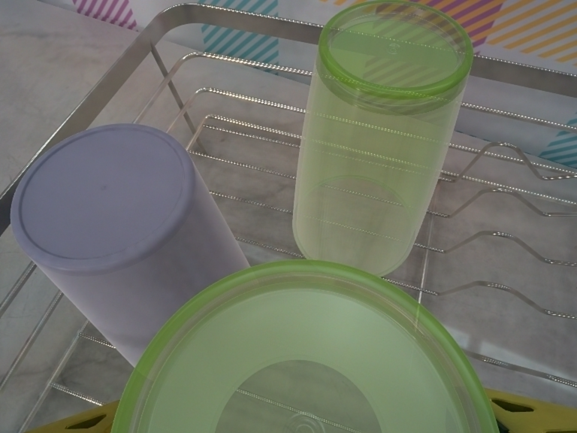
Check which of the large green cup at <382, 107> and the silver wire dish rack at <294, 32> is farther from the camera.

the silver wire dish rack

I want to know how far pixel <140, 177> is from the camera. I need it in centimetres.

13.4 centimetres

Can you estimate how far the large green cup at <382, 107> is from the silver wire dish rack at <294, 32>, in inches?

5.8 inches

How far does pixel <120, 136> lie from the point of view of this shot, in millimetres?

145 millimetres

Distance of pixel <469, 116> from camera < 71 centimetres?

yes

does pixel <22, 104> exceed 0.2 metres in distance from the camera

yes

